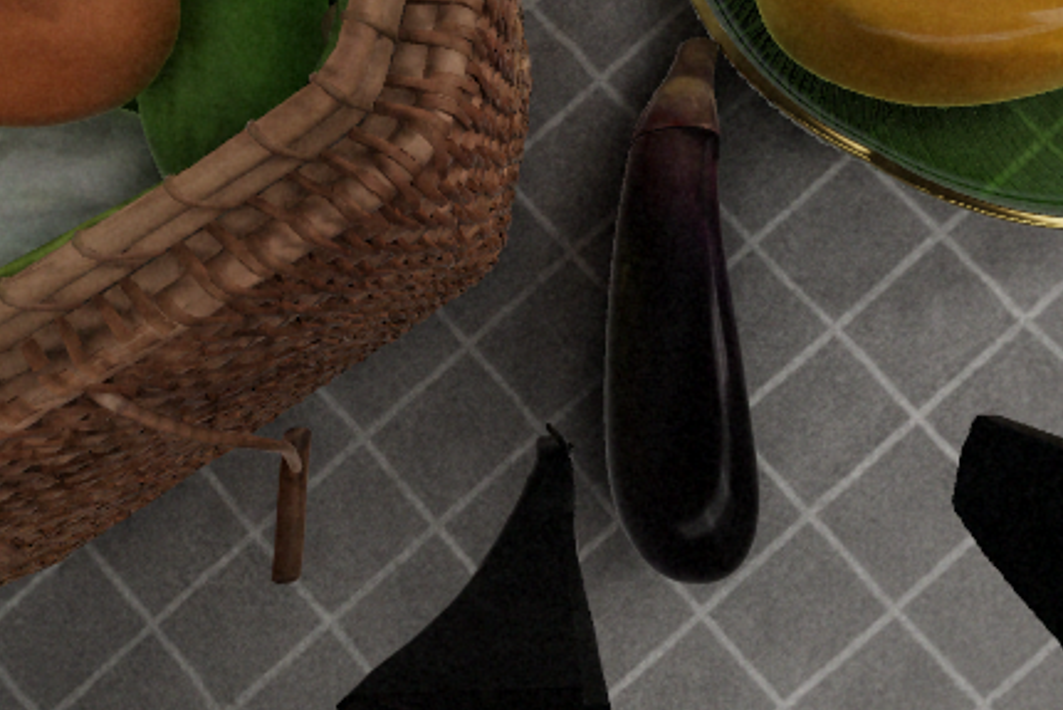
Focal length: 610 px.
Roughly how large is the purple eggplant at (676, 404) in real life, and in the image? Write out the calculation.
Real size ≈ 14.1 cm
Endpoints: (648, 101), (693, 583)
Size in pixels = √((693 − 648)² + (583 − 101)²) = 484 px
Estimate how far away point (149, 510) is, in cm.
20.9
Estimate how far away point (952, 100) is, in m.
0.18
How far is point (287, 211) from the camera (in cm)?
9.4
